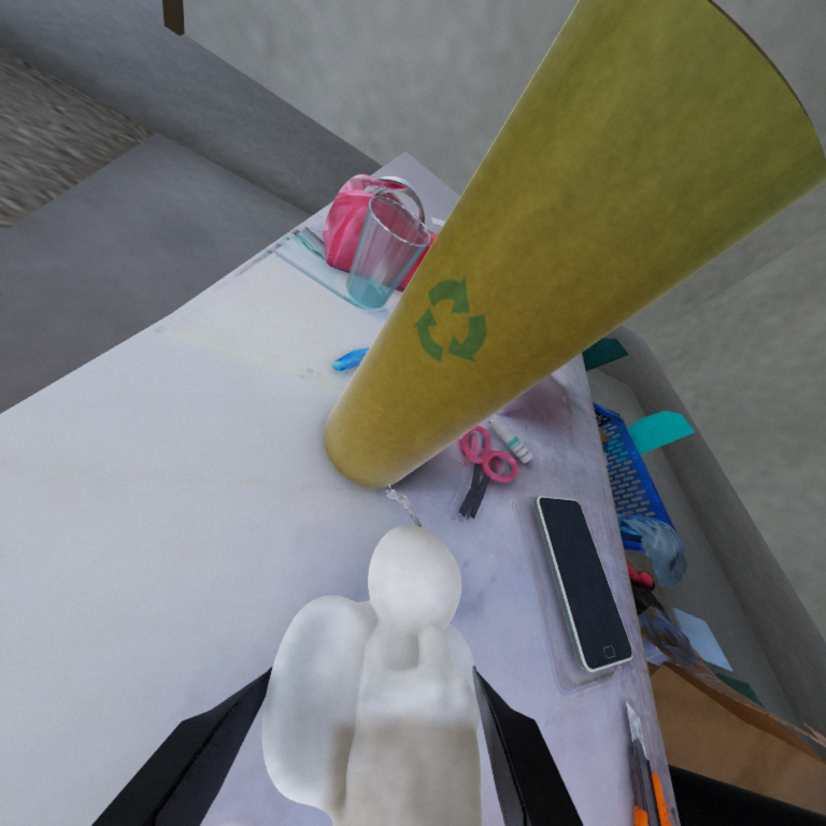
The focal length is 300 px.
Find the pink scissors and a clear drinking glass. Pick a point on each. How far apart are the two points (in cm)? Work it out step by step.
Pink scissors: at (483, 485), depth ≈ 32.2 cm
Clear drinking glass: at (375, 266), depth ≈ 32.7 cm
Gap across the image ≈ 26.3 cm
Depth gap = 32.7 − 32.2 = 0.5 cm
Distance = √(gap across the image² + depth gap²) = √(26.3² + 0.5²) = 26.3 cm
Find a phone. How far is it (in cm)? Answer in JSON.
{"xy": [556, 525], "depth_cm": 33.7}
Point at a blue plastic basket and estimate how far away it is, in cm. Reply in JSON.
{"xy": [626, 439], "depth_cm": 88.0}
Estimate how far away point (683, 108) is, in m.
0.070
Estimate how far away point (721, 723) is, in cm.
80.8
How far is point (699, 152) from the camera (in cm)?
7.4
